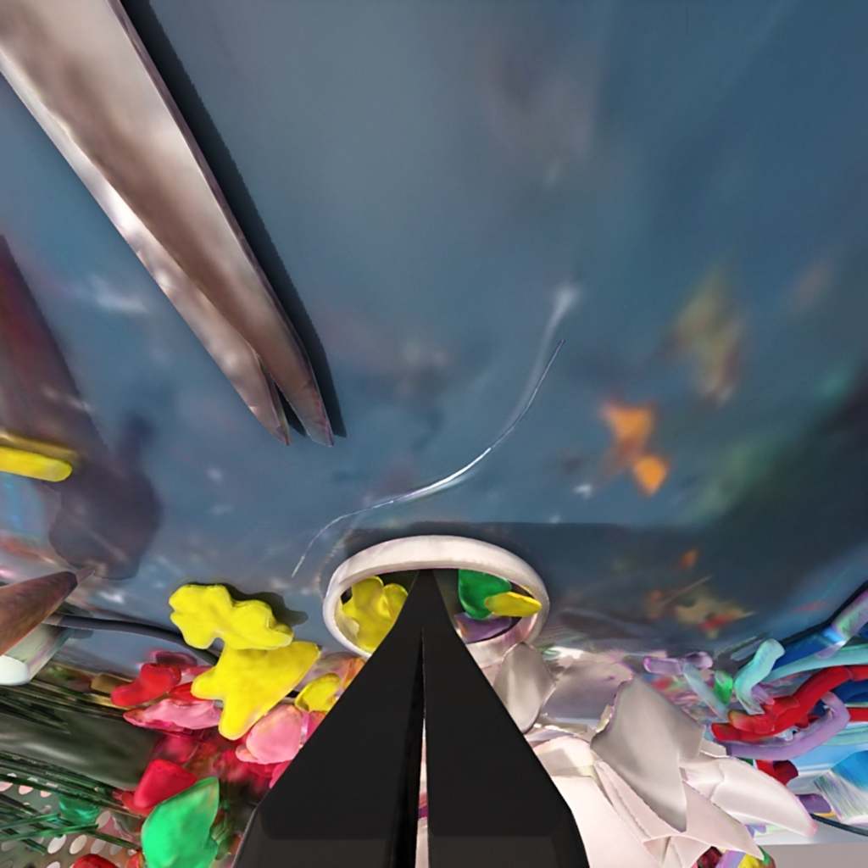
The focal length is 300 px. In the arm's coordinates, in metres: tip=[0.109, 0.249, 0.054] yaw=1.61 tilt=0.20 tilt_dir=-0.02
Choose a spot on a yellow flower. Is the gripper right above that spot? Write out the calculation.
Yellow flower: at (267, 677)
Spot straight below the gripper: (426, 570)
Offset right in the image ≈ -0.078 m
Offset up in the image ≈ -0.070 m
Image right, in the arm's axes = (cos(yaw), sin(yaw)) = (cos(1.61), sin(1.61)) = (-0.039, 0.999)
Image up, in the arm's axes = (-sin(yaw), cos(yaw)) = (-0.999, -0.039)
Move = offset right · image right + offset up · image up = -0.078 · (-0.039, 0.999) + (-0.070) · (-0.999, -0.039) = (0.073, -0.075) m
Target = tip + move = (0.109, 0.249) + (0.073, -0.075) = (0.182, 0.174) m
Distance to move = √(0.073² + (-0.075)²) = 0.105 m
Lined up (within 0.02 m)? 0.105 ≥ 0.02, so no
